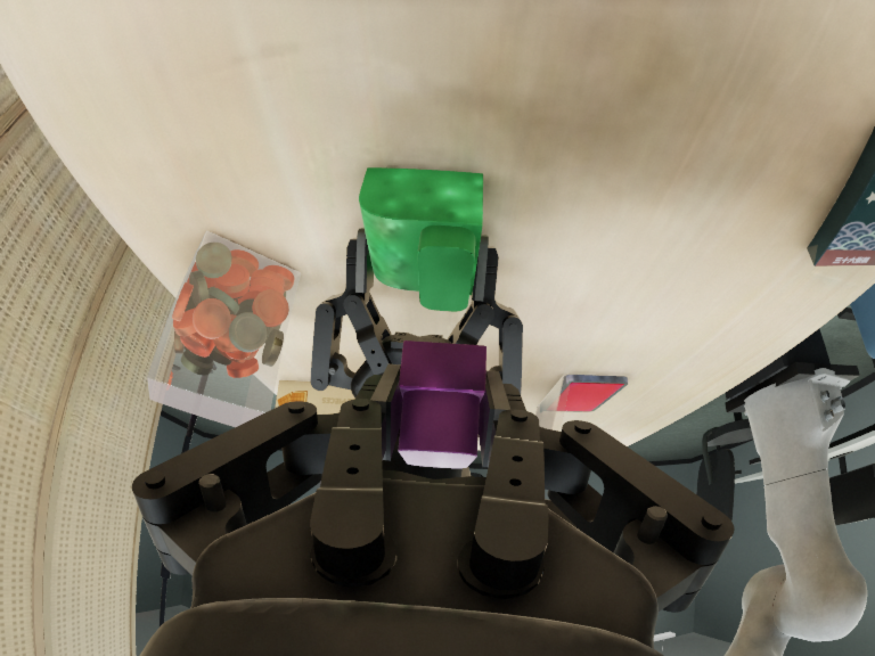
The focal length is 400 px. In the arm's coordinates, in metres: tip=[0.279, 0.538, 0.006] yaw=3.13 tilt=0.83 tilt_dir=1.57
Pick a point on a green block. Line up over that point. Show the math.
Green block: at (422, 232)
Where the gripper would land: (449, 258)
Gap right in the image ≈ -0.013 m
Gap up in the image ≈ 0.004 m
Image right, in the arm's axes = (cos(yaw), sin(yaw)) = (cos(3.13), sin(3.13)) = (-1.000, 0.012)
Image up, in the arm's axes = (-sin(yaw), cos(yaw)) = (-0.012, -1.000)
Move = gap right × image right + gap up × image up = -0.013 × (-1.000, 0.012) + 0.004 × (-0.012, -1.000) = (0.013, -0.004) m
Target = tip + move = (0.279, 0.538) + (0.013, -0.004) = (0.292, 0.534) m
Length of the move = √(0.013² + (-0.004)²) = 0.014 m
Lined up already (within 0.02 m)? 0.014 < 0.02, so yes
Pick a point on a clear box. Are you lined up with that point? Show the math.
Clear box: at (221, 362)
Where the gripper would land: (449, 258)
Gap right in the image ≈ -0.140 m
Gap up in the image ≈ -0.067 m
Image right, in the arm's axes = (cos(yaw), sin(yaw)) = (cos(3.13), sin(3.13)) = (-1.000, 0.012)
Image up, in the arm's axes = (-sin(yaw), cos(yaw)) = (-0.012, -1.000)
Move = gap right × image right + gap up × image up = -0.140 × (-1.000, 0.012) + (-0.067) × (-0.012, -1.000) = (0.141, 0.065) m
Target = tip + move = (0.279, 0.538) + (0.141, 0.065) = (0.420, 0.603) m
Length of the move = √(0.141² + 0.065²) = 0.155 m
Lined up (within 0.02 m)? 0.155 ≥ 0.02, so no
